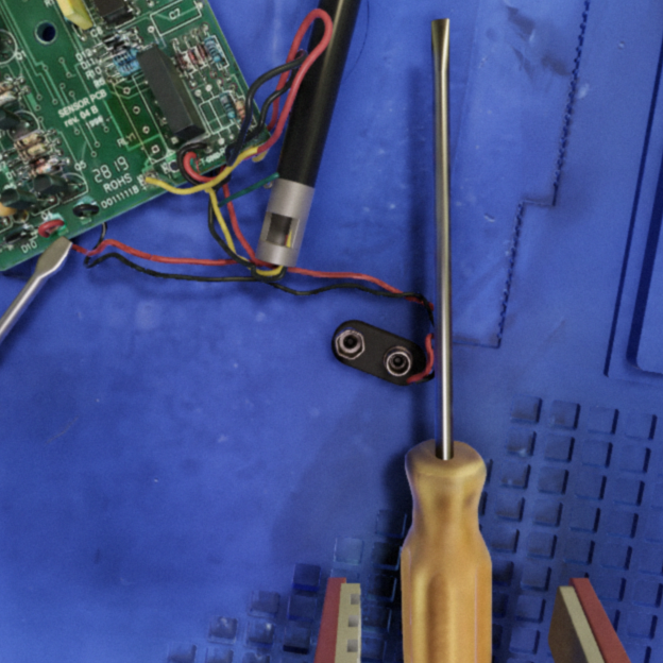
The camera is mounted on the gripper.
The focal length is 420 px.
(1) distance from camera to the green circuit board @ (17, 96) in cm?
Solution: 10.1
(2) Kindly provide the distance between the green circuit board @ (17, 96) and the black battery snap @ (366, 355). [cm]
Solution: 10.4
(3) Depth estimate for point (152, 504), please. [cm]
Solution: 12.8
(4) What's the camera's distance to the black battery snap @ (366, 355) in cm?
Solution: 10.7
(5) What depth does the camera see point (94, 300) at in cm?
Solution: 11.6
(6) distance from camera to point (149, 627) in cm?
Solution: 13.7
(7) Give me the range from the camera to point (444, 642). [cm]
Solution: 10.3
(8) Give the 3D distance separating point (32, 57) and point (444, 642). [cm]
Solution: 16.3
